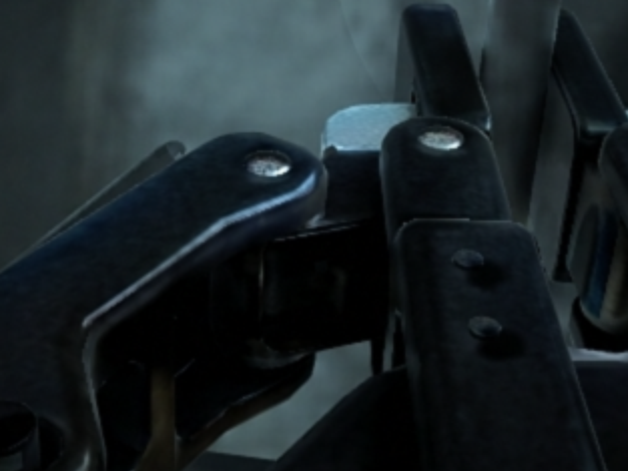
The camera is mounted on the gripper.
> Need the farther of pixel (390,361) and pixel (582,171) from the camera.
That's pixel (582,171).
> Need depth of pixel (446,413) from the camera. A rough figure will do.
Maybe 8 centimeters.
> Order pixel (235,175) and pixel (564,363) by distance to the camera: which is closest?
It looks like pixel (564,363) is nearer.
